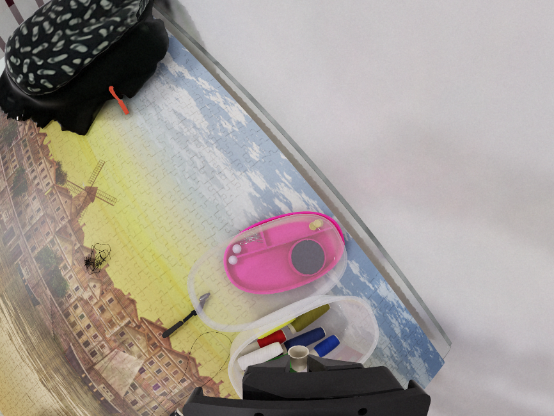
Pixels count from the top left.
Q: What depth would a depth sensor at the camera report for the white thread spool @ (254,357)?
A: ~9.3 inches
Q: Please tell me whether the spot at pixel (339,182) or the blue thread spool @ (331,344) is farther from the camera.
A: The spot at pixel (339,182)
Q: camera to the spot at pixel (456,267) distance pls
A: ~8.9 inches
